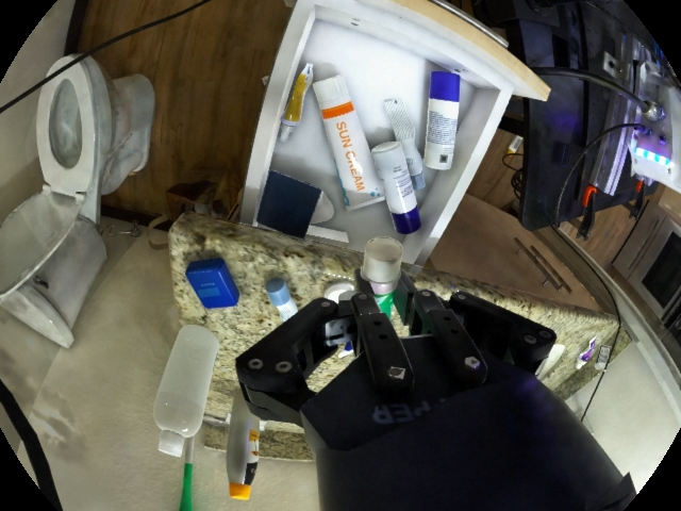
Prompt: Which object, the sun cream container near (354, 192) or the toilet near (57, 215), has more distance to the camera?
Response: The toilet

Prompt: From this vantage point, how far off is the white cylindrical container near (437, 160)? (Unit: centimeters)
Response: About 28.2 centimeters

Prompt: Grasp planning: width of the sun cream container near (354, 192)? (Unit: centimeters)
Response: About 4.2 centimeters

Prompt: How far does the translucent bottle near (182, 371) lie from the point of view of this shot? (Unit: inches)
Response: About 9.0 inches

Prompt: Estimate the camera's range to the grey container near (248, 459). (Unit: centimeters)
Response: About 30.1 centimeters

